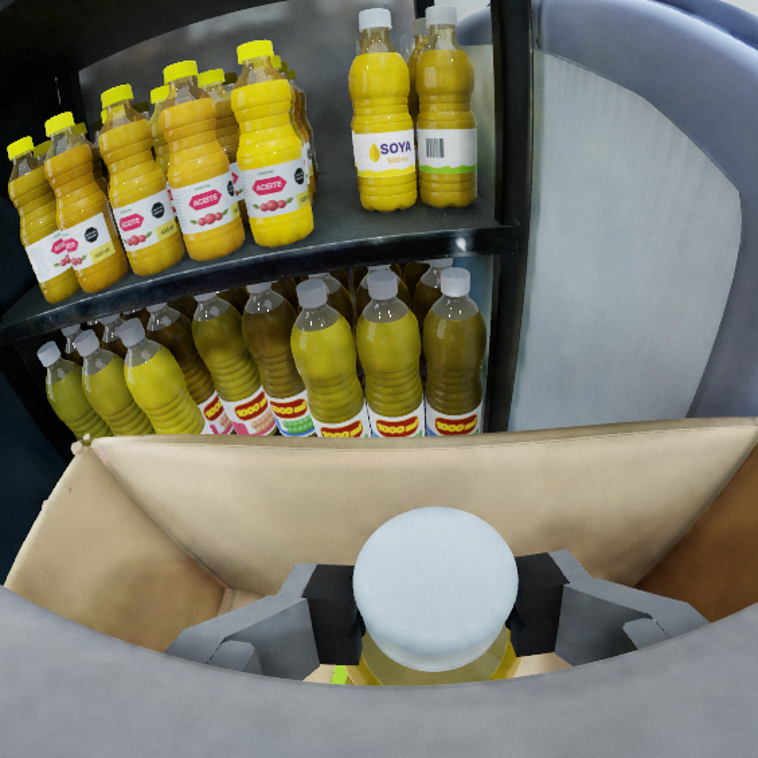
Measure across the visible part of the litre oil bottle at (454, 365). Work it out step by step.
Real size: about 6.7 cm
Endpoints: (427, 365), (482, 365)
Apparent size = 482 - 427 = 55 px
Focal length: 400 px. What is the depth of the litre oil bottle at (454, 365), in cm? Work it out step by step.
Depth = focal length * real size / apparent size = 400 * 6.7 / 55 = 48.7 cm
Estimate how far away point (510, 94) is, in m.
0.274
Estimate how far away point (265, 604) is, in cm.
6.0
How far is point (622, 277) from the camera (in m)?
0.244
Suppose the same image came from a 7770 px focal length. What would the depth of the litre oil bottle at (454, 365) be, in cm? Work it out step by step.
Depth = focal length * real size / apparent size = 7770 * 6.7 / 55 = 946.5 cm
